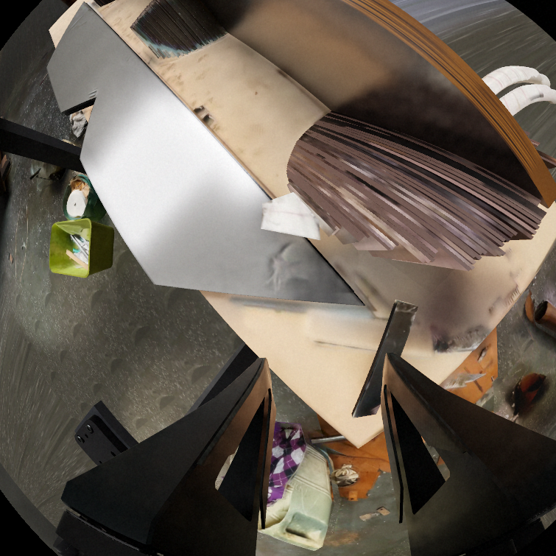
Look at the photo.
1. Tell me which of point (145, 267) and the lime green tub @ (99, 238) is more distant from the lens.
The lime green tub @ (99, 238).
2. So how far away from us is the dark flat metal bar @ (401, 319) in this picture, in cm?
14.4 cm.
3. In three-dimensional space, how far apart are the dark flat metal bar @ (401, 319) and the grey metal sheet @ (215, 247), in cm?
11.9 cm.
